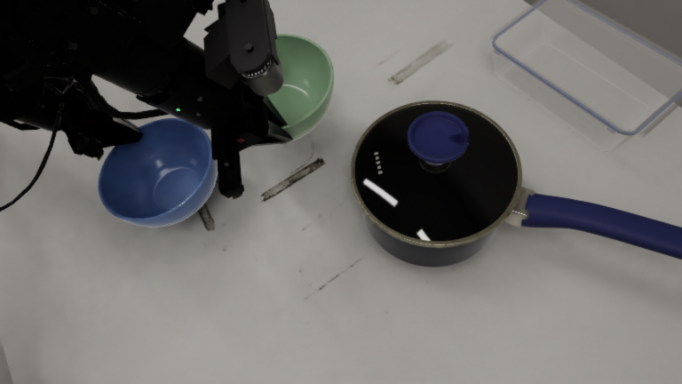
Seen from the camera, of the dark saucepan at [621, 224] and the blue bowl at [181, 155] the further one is the blue bowl.
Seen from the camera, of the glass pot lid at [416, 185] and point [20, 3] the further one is the glass pot lid at [416, 185].
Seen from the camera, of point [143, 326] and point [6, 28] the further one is point [143, 326].
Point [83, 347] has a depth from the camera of 0.497 m.
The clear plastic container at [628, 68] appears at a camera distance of 0.513 m.
